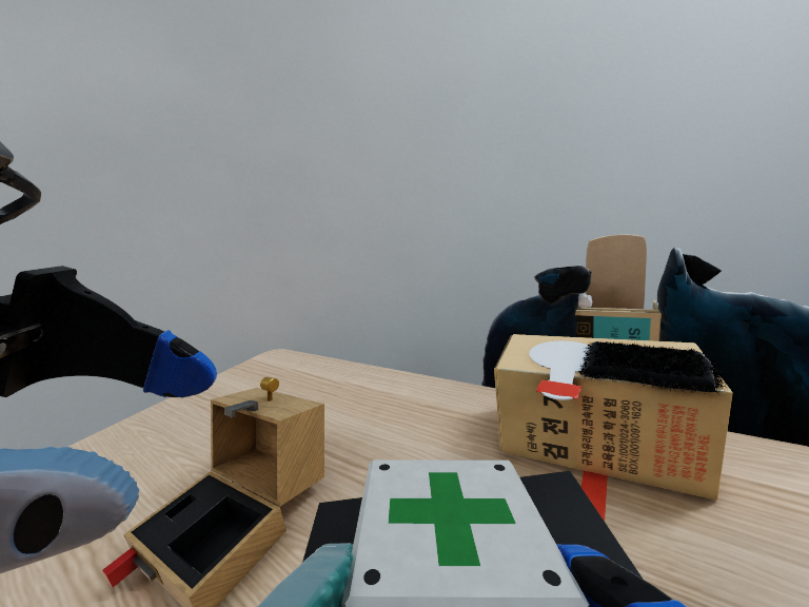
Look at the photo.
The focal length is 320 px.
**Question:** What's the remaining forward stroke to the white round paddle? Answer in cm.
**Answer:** about 17.8 centimetres

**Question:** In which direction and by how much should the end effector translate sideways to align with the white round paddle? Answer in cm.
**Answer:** right by 11.8 centimetres

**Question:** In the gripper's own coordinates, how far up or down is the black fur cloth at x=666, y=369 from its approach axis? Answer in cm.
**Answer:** up by 0.6 centimetres

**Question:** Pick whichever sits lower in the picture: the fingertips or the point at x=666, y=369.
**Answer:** the fingertips

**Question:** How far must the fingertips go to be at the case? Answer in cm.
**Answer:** about 30.2 centimetres

